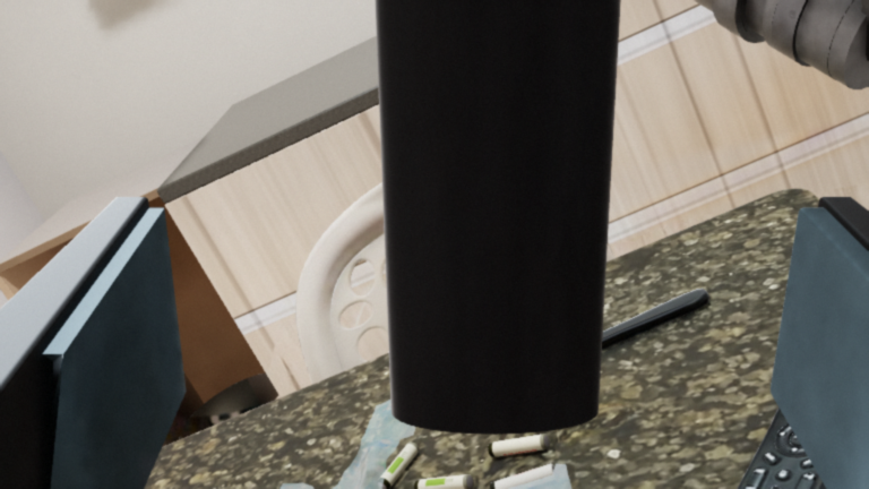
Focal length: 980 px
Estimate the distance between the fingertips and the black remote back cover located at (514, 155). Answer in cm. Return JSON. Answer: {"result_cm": 3.1}
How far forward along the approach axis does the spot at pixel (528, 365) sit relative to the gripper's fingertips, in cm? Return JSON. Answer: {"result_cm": 2.8}
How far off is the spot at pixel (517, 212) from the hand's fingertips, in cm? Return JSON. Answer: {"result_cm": 2.9}
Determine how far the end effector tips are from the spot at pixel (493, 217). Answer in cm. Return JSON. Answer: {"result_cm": 2.8}
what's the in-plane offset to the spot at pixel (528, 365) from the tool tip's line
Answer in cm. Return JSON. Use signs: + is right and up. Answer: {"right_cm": 1.0, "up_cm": -2.6}
